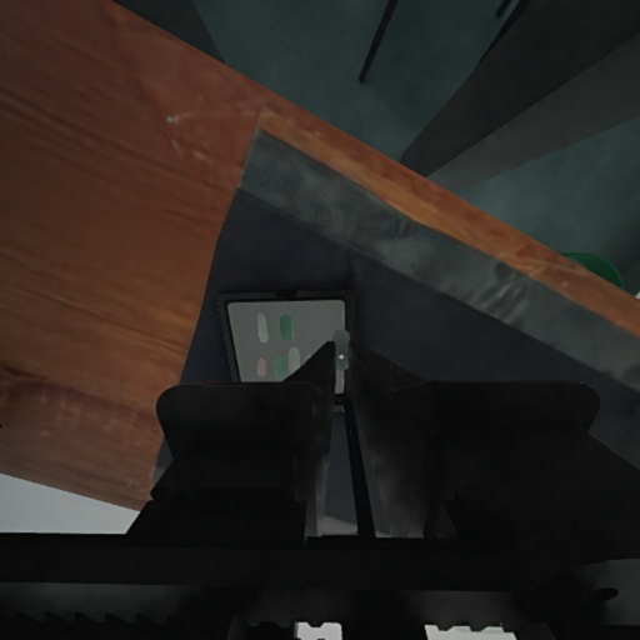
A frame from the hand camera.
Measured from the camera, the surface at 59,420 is 18.8 cm away.
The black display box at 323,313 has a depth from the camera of 14.0 cm.
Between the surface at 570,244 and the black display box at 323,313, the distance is 124.1 cm.
